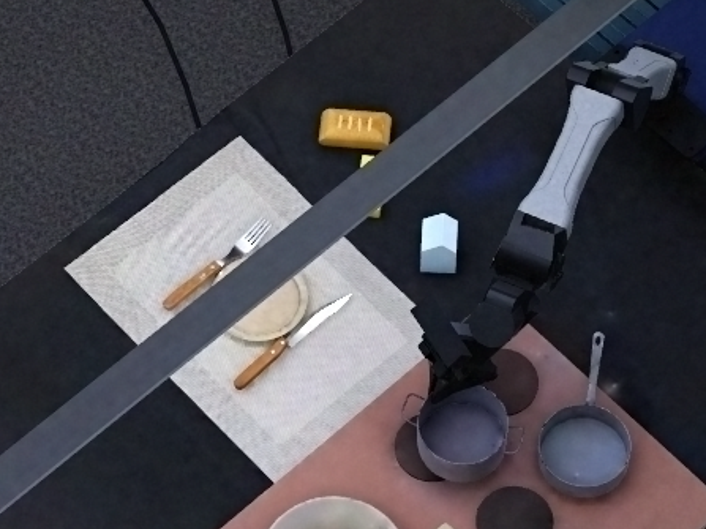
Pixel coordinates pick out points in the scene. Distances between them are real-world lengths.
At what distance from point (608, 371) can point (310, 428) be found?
39.9 centimetres

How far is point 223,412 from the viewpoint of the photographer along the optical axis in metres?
3.85

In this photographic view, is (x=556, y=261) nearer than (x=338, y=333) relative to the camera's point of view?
Yes

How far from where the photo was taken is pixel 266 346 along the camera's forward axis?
389.6cm

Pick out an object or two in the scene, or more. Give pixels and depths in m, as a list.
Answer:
- orange brown bread (371, 123): 4.034 m
- white milk carton (441, 258): 3.918 m
- grey deep pot (466, 431): 3.759 m
- grey shallow saucepan (566, 444): 3.769 m
- fork (171, 302): 3.916 m
- knife (240, 384): 3.853 m

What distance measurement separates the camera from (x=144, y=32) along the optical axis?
5.14 metres

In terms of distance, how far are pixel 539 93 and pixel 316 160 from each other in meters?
0.33

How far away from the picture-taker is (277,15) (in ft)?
16.91

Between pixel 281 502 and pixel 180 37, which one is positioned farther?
pixel 180 37

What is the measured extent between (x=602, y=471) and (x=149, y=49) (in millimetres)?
1659

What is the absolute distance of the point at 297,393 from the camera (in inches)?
151.99

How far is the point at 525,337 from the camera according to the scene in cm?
385.5

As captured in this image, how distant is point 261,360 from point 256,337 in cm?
3.6

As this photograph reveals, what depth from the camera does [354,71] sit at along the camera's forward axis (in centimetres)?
411.5

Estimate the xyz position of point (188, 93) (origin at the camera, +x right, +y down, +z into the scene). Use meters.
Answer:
(-0.282, -0.293, 5.068)

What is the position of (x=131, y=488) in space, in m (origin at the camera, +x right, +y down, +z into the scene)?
(-0.285, 0.289, 3.796)

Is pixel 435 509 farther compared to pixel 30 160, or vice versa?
pixel 30 160

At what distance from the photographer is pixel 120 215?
4001 millimetres
